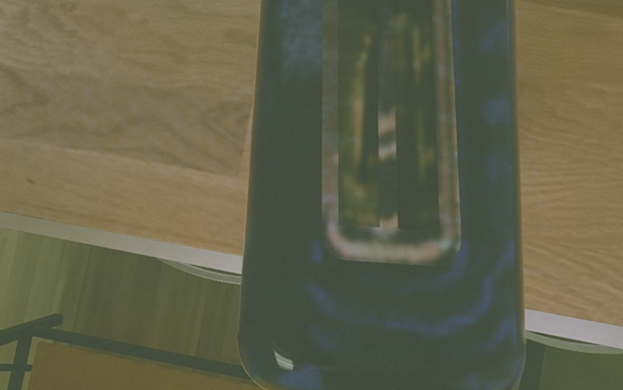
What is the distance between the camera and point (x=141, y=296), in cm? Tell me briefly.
Point (x=141, y=296) lies at roughly 124.8 cm from the camera.
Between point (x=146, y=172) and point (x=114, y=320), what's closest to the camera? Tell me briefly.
Looking at point (x=146, y=172) and point (x=114, y=320), the camera sits closer to point (x=146, y=172).
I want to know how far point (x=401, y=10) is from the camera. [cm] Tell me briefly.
From the viewpoint of this photo, point (x=401, y=10) is 15.9 cm away.
